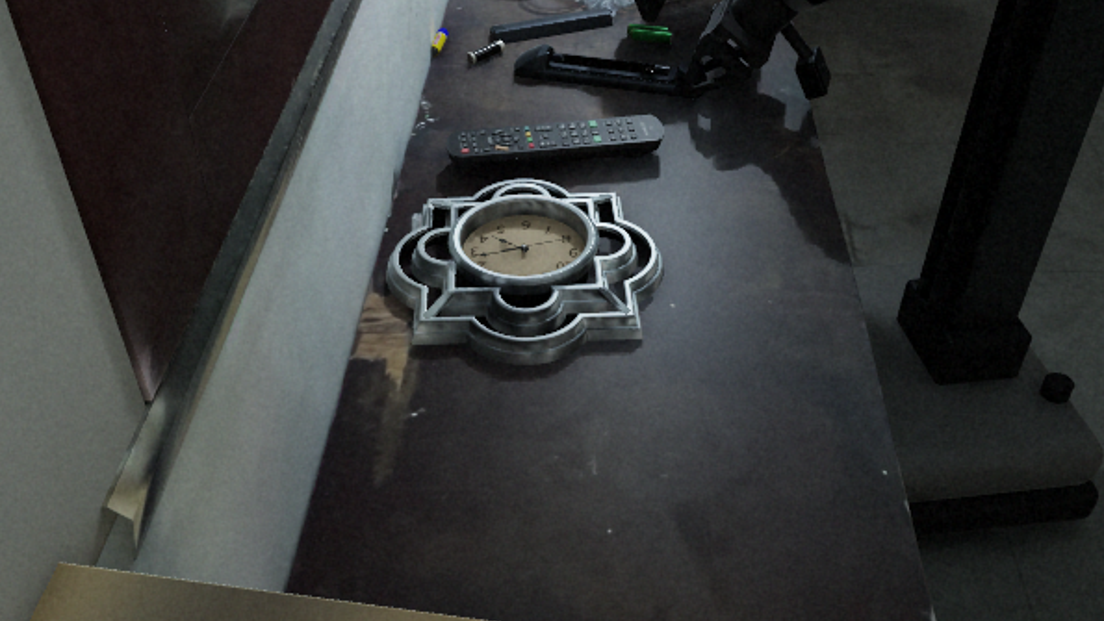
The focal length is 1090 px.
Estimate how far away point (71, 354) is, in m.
0.443
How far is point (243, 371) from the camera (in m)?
0.648
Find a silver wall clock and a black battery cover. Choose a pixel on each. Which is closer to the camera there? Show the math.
Silver wall clock: pixel (524, 228), depth ≈ 101.8 cm
Black battery cover: pixel (546, 28), depth ≈ 134.8 cm
Depths: 101.8 < 134.8
Closer: silver wall clock
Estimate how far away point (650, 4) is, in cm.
133.1
